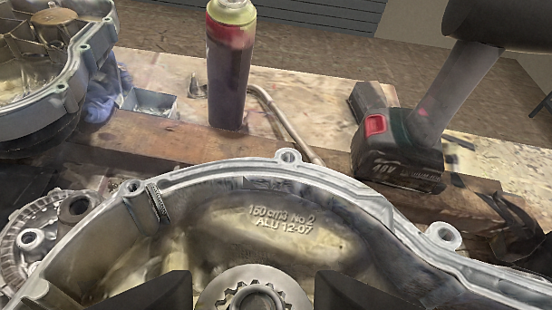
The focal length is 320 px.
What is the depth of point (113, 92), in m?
0.405
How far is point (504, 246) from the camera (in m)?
0.371
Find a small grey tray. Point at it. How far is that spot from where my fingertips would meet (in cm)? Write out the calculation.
Where the fingertips would meet: pixel (244, 294), depth ~ 7.2 cm
Small grey tray: pixel (155, 97), depth ~ 42.3 cm
Ahead = object depth - fingertip depth = 42.3 - 7.2 = 35.1 cm
Right of the fingertips ~ -12.7 cm
Down from the fingertips ~ -16.1 cm
Distance = sqrt(ahead**2 + right**2 + down**2) = sqrt(35.1**2 + (-12.7)**2 + (-16.1)**2) = 40.7 cm
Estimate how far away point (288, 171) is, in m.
0.135
